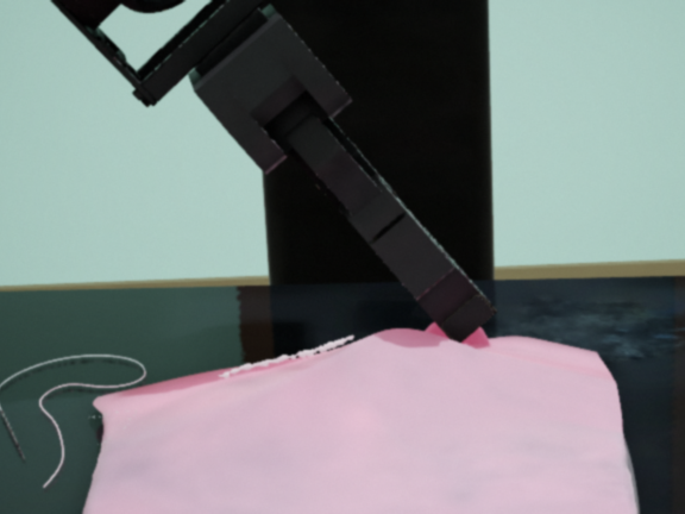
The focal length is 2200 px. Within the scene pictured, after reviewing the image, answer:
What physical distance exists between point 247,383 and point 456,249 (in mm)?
408

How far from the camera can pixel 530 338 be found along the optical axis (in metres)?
1.119

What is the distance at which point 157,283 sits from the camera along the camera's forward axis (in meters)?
2.797

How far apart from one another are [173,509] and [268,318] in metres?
0.218

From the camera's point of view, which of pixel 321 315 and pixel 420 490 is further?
pixel 321 315

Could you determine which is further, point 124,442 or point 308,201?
point 308,201

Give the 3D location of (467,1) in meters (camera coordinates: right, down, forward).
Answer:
(0.078, -0.159, 1.375)

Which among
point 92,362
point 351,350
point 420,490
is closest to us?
point 420,490

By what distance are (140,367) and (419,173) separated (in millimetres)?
342

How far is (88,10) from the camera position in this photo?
1049 mm

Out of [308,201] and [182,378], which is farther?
[308,201]

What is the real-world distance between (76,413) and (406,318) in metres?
0.192

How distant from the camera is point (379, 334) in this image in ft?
3.523

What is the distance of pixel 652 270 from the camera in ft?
9.129

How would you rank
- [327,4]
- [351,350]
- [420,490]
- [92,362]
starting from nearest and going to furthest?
[420,490] → [351,350] → [92,362] → [327,4]

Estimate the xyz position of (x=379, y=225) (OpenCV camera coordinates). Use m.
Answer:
(0.018, -0.015, 1.061)

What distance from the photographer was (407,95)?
1.399 meters

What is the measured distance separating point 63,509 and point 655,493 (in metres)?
0.267

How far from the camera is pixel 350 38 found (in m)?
1.384

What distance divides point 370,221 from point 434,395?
89 millimetres

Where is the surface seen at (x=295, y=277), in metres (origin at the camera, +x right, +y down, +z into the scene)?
(-0.031, 0.014, 1.447)

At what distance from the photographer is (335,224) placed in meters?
1.432

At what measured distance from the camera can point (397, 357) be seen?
3.501 ft
